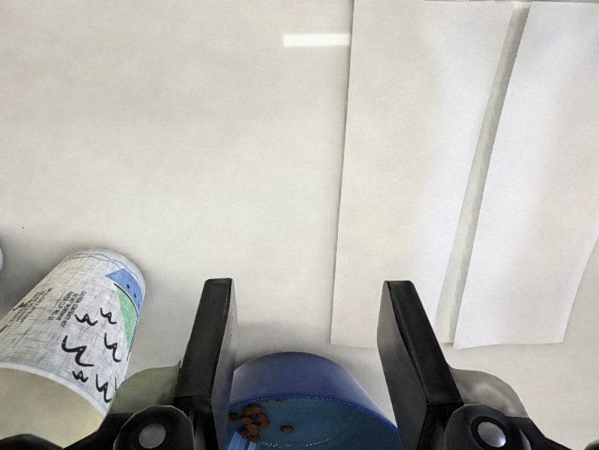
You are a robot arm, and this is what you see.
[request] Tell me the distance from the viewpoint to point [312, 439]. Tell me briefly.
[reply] The distance from the camera to point [312, 439] is 0.390m.
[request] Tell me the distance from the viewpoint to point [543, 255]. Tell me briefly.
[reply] The distance from the camera to point [543, 255] is 0.300m.
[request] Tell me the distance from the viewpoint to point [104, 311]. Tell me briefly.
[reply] The distance from the camera to point [104, 311] is 0.240m.
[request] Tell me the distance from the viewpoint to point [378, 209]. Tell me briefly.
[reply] The distance from the camera to point [378, 209] is 0.274m.
